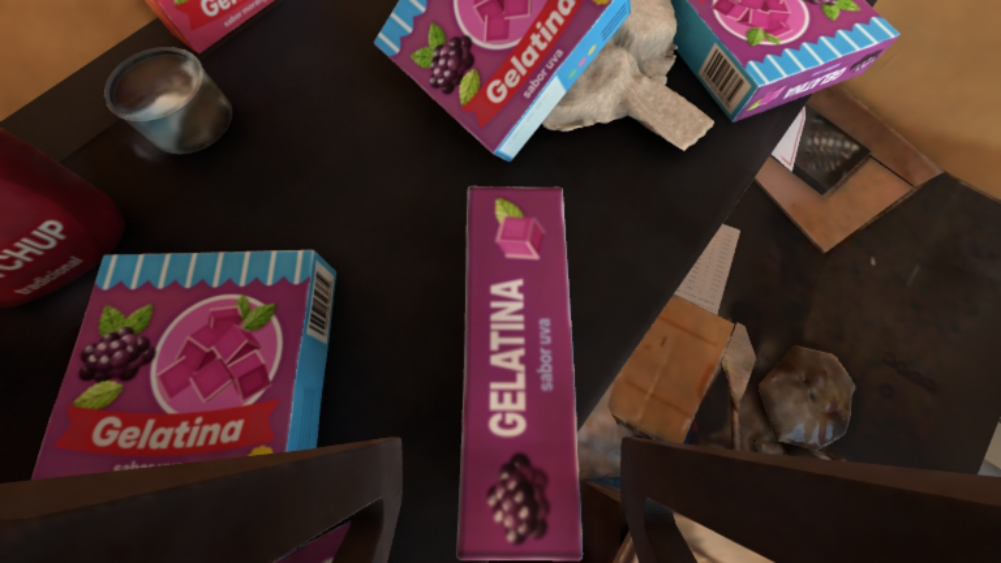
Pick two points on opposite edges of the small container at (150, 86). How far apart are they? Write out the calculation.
Actual size: about 4.6 cm
Opposite edges: (143, 135), (199, 62)
Size in the image = sqrt((199 - 143)^2 + (135 - 62)^2) = 92 px
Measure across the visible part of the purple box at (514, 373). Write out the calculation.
Actual size: about 2.6 cm
Opposite edges: (464, 373), (574, 373)
Size in the image = 574 - 464 = 110 px
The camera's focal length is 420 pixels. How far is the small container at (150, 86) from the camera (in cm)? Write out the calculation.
Depth = focal length * actual size / size in the image = 420 * 4.6 / 92 = 21.0 cm
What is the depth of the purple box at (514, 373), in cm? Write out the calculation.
Depth = focal length * actual size / size in the image = 420 * 2.6 / 110 = 9.9 cm
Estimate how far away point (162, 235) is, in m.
0.21
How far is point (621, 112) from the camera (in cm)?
22.7
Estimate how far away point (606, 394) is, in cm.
42.7
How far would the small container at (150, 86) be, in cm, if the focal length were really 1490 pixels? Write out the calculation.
Depth = focal length * actual size / size in the image = 1490 * 4.6 / 92 = 74.5 cm
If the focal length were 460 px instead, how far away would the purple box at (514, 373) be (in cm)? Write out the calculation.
Depth = focal length * actual size / size in the image = 460 * 2.6 / 110 = 10.9 cm
